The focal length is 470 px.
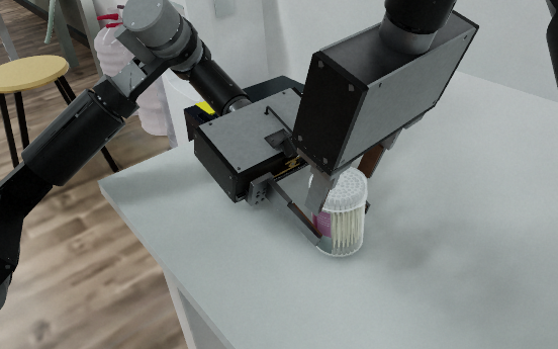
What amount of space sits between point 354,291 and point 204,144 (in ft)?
0.711

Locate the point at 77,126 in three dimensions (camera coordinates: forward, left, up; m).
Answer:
(0.546, 0.235, 0.056)

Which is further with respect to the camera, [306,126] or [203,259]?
[203,259]

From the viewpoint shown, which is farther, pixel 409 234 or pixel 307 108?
pixel 409 234

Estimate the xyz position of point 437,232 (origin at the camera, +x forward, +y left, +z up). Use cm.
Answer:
(49.7, -16.9, -6.2)

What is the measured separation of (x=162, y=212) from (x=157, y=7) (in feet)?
0.767

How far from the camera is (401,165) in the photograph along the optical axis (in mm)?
601

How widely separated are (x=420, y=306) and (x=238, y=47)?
1.278 m

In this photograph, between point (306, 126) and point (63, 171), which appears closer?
point (306, 126)

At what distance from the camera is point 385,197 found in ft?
1.805

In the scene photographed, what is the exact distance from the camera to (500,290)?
42.8 centimetres

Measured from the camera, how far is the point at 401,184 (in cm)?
56.8

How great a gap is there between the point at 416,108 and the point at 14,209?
47.2 cm

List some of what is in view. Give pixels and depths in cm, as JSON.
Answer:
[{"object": "stool", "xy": [54, 68], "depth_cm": 178.5}]

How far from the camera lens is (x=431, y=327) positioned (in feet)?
1.322

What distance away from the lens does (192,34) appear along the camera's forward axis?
21.97 inches

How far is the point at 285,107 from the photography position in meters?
0.546

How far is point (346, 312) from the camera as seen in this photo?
1.388 ft
